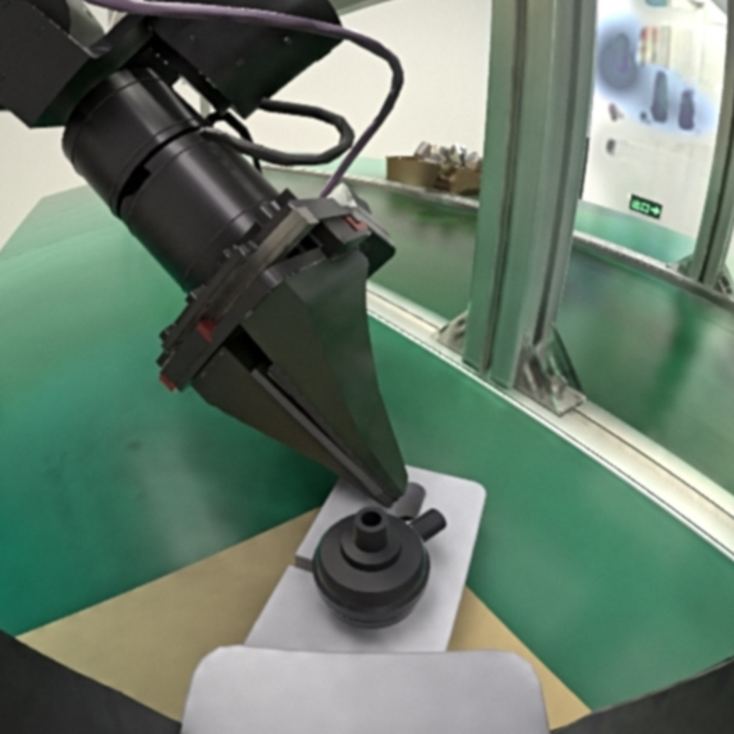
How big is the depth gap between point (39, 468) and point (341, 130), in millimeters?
28 millimeters.
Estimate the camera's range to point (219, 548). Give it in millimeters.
166 millimeters.
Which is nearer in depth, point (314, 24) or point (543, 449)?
Point (314, 24).
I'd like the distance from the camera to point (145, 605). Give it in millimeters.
137 millimeters.
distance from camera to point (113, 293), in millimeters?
425 millimeters.
